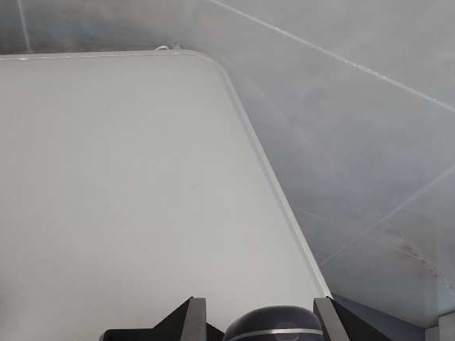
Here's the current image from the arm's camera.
1. what sideways move puts the gripper in line with point <98, 253>? No need to be exact.
Left by 6 inches
2. Right or left: which way to slide the gripper toward point <61, 170>?
Left
3. In gripper-forward terms, how far away is point <61, 170> from the tips? No need to be exact.
12 inches
4. Report the depth value at point <98, 253>. No need to be exact.
16 inches
